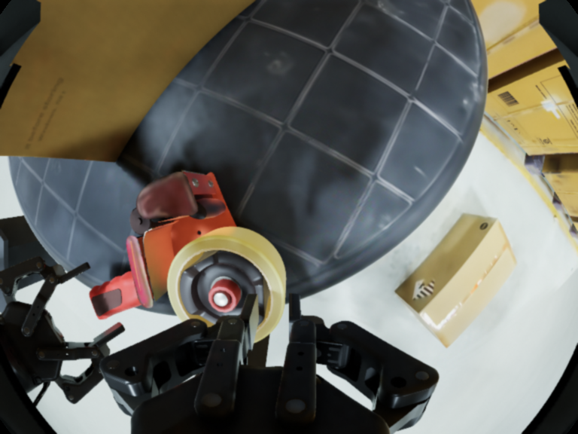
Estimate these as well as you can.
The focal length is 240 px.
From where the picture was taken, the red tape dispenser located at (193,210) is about 16.7 cm away.
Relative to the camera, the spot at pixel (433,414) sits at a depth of 107.7 cm.
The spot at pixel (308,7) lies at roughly 20.7 cm from the camera.
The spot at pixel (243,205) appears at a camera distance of 23.1 cm.
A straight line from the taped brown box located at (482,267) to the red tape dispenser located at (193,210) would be 100.8 cm long.
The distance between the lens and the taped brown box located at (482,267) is 72.1 cm.
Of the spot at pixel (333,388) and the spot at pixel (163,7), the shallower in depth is the spot at pixel (333,388).
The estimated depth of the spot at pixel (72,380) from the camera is 12.9 cm.
